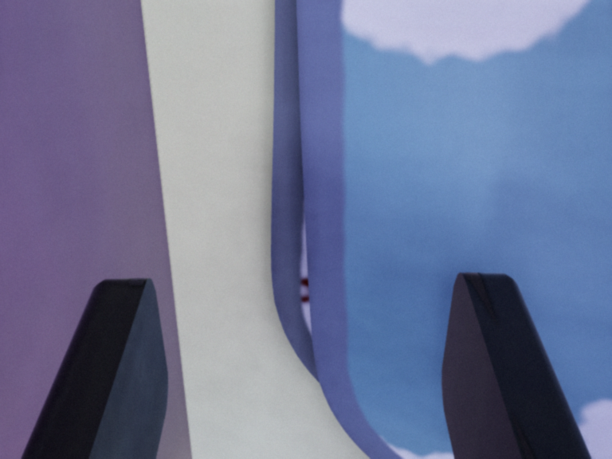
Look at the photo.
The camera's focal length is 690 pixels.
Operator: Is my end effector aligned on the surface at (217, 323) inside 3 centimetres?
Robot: no
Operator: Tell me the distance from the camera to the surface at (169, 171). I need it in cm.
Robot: 16.8
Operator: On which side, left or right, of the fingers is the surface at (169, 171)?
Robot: left
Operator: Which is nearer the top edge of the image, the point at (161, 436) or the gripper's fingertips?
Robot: the gripper's fingertips
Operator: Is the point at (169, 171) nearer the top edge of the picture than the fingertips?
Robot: yes
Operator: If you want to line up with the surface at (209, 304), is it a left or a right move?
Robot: left
